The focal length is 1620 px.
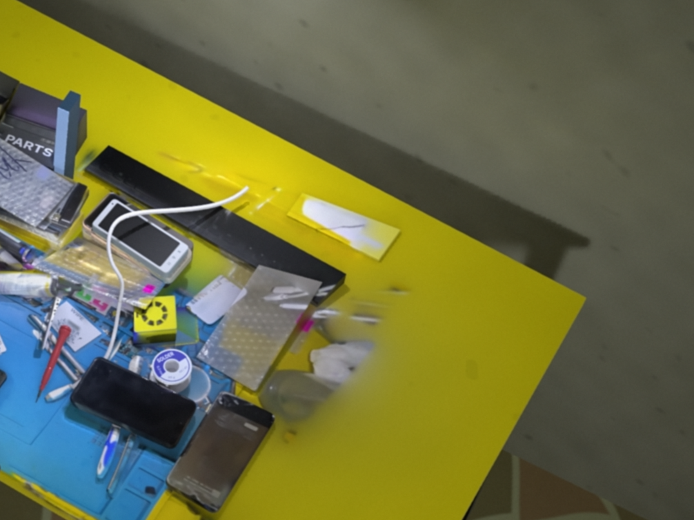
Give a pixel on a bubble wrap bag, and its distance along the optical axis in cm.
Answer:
[0,162], 234.2 cm

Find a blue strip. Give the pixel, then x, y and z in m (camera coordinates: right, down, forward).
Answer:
(68,159), at (-0.405, -0.146, 2.350)

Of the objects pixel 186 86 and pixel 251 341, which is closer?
pixel 251 341

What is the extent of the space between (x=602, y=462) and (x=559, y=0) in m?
1.098

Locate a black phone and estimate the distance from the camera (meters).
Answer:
(126, 391), 2.206 meters

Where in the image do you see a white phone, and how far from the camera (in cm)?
[127,236], 229.1 cm

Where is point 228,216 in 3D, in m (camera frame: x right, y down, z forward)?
(-0.175, -0.065, 2.389)

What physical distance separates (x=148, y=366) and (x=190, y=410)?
101mm

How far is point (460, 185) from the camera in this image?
8.405 ft

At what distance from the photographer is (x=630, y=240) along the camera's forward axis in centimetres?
247.8

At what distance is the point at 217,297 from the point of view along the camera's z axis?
2330 millimetres

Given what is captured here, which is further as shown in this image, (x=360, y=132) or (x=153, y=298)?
(x=360, y=132)

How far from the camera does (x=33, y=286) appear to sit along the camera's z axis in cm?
227.4

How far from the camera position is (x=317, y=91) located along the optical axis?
2.545 m

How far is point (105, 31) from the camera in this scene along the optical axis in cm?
267.1

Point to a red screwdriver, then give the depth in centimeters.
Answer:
(64, 334), 224.4 centimeters

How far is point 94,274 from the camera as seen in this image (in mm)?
2305

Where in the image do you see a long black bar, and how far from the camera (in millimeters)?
[249, 247], 2369 millimeters

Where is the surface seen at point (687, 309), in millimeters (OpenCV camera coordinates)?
(533, 78, 2543)

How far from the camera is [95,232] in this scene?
7.565 ft

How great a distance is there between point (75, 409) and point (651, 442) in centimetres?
112.7

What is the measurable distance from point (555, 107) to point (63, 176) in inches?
28.26

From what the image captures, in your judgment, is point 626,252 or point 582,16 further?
point 626,252
